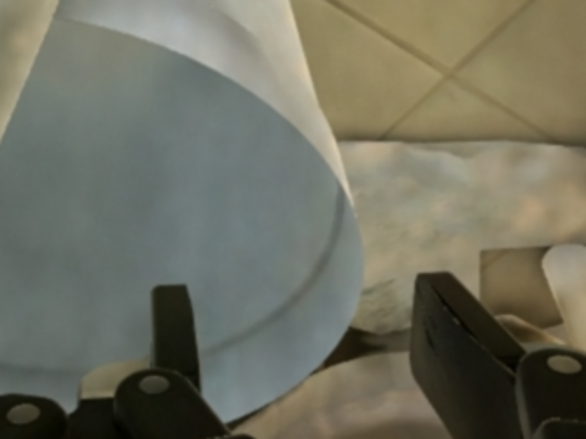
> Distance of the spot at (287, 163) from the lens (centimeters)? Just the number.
25.1
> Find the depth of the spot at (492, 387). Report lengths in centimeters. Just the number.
14.1
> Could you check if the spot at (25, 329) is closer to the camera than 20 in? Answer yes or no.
yes
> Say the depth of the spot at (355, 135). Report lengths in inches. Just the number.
16.9
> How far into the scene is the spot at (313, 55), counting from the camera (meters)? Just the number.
0.395
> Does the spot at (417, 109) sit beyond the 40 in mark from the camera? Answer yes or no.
no
